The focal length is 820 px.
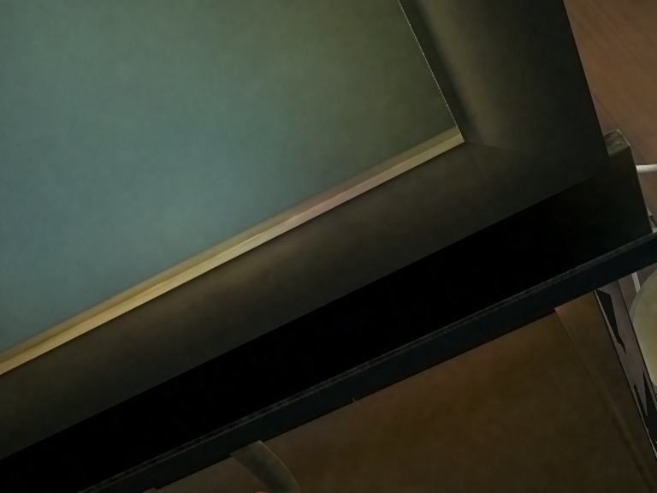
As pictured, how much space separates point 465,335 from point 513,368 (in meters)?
0.884

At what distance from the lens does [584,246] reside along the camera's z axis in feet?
1.677

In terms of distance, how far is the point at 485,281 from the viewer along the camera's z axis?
0.517 meters

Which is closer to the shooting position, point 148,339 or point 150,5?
point 150,5

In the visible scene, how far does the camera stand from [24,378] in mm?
490

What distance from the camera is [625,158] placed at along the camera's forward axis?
0.466 m

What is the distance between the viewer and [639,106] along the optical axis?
70.20 inches

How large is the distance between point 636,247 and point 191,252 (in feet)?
0.919

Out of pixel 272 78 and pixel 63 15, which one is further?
pixel 272 78

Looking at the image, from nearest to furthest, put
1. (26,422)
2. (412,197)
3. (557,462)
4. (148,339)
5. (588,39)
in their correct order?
(412,197) < (148,339) < (26,422) < (557,462) < (588,39)

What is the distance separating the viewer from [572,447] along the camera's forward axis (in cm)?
126.3

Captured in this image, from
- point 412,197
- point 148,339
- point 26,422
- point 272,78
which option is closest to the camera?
point 272,78

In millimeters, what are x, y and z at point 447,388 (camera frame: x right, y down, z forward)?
(208, 247, 1425)

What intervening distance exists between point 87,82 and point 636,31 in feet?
5.971

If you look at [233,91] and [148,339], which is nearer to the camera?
[233,91]

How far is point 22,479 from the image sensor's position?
0.571 metres

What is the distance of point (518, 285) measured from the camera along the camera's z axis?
1.725ft

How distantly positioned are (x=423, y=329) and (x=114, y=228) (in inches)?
8.45

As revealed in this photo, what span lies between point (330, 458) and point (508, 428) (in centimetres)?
32.0

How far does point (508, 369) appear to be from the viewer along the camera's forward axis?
54.91 inches

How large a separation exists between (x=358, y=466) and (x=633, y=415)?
0.747 m

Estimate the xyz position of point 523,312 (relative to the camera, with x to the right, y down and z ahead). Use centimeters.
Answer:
(13.0, 4.4, 54.4)

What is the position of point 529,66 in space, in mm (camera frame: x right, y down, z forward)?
(100, -89, 405)
